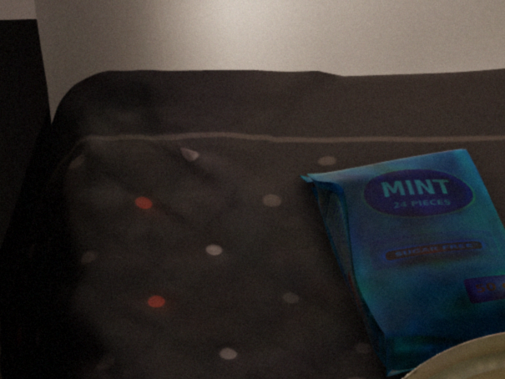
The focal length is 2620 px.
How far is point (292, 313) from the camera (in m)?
1.233
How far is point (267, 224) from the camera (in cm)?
128.0
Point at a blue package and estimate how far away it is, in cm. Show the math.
Location: (451, 255)
Edges: (346, 283), (499, 217)
Size in the image = sqrt((499 - 346)^2 + (283 - 217)^2) = 167 px
Real size: about 8.1 cm
Depth = focal length * real size / size in the image = 2620 * 8.1 / 167 = 127.1 cm
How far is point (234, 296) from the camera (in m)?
1.239
